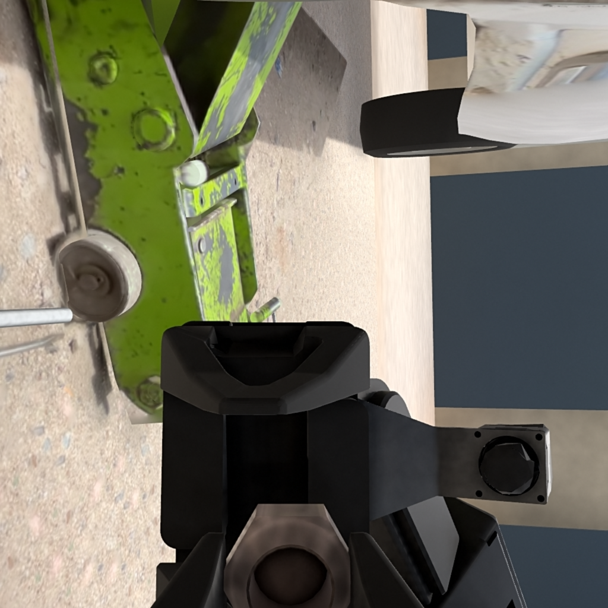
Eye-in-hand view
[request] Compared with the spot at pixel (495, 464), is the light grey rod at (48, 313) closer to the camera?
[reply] No.
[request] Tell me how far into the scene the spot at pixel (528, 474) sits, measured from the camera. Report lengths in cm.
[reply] 22.5 cm.
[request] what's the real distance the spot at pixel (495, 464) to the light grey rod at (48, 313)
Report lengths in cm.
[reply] 52.5 cm.
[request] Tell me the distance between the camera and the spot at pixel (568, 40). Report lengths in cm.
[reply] 63.5 cm.
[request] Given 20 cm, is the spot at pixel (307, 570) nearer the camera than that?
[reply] Yes.
